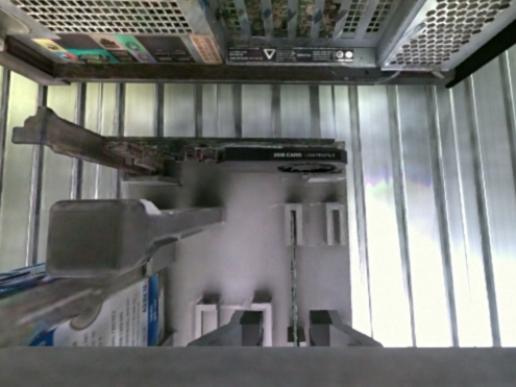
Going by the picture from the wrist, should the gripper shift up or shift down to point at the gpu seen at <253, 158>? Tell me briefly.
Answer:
Needs to go up.
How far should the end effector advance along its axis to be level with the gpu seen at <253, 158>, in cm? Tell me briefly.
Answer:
2.0 cm forward.
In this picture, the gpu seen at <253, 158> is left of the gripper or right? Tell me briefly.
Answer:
Going by the photo, left.
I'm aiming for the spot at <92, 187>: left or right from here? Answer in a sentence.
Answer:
I'm going with left.
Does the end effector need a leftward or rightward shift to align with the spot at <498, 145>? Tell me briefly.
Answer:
Confirmed: right.
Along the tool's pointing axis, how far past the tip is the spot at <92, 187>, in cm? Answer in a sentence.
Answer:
It's 10.5 cm.
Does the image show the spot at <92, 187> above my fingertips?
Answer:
Yes.
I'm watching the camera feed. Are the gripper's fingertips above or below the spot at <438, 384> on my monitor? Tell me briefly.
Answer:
The gripper's fingertips appear above the spot at <438, 384> in the image.
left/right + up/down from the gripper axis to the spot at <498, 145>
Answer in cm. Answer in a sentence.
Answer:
The gripper should go 21.4 cm right and 12.0 cm up.
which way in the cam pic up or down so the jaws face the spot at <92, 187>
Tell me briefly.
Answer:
Up in the wrist-cam view.
